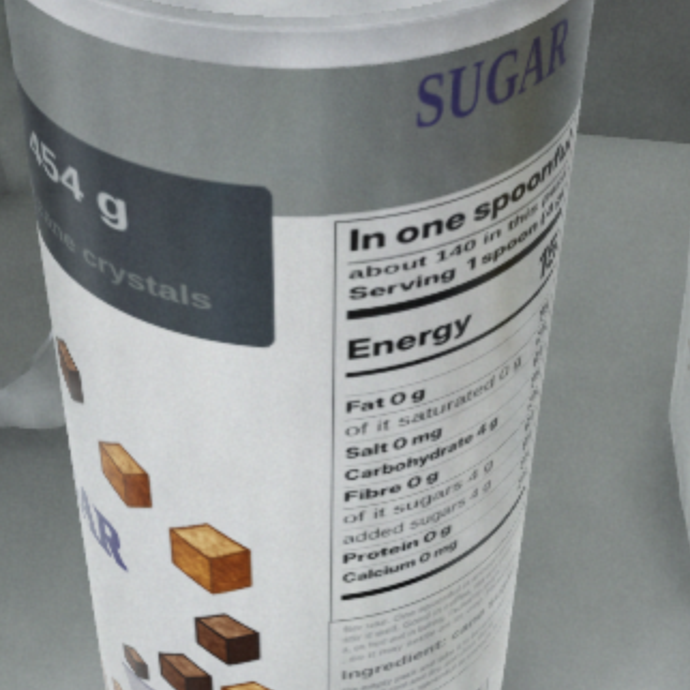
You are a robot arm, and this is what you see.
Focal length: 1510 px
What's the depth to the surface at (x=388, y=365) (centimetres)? The surface at (x=388, y=365) lies at roughly 19.7 cm from the camera.
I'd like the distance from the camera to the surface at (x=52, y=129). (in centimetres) The depth of the surface at (x=52, y=129) is 19.0 cm.
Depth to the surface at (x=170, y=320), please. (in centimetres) From the lens, the surface at (x=170, y=320) is about 19.4 cm away.
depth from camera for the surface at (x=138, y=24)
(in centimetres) The surface at (x=138, y=24) appears at a camera distance of 16.9 cm.
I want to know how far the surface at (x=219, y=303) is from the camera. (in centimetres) In this image, the depth of the surface at (x=219, y=303) is roughly 19.0 cm.
